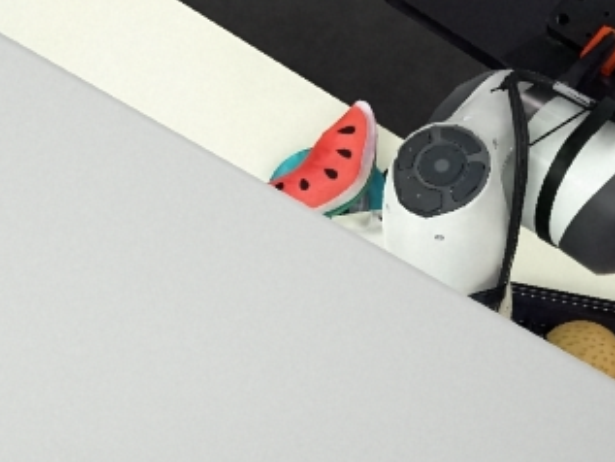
**Does point (340, 88) appear deeper in the image than point (602, 26)?**
yes

**Can you see whether point (466, 330) or point (606, 332) is farther from the camera? Tell me briefly.**
I'd go with point (606, 332).

**In this image, is point (64, 74) over 1.7 metres away from the camera?**
yes

**So which is further, point (70, 177) or point (330, 214)? Tell me briefly.**
The more distant is point (330, 214).

**What is the Euclidean distance between point (64, 74) and point (330, 214)? (in metres) Tell me briefly.**
approx 1.76 metres

**Please give distance of point (602, 26) from point (340, 88). (in metres) Tell me briefly.**
0.96 metres or so.

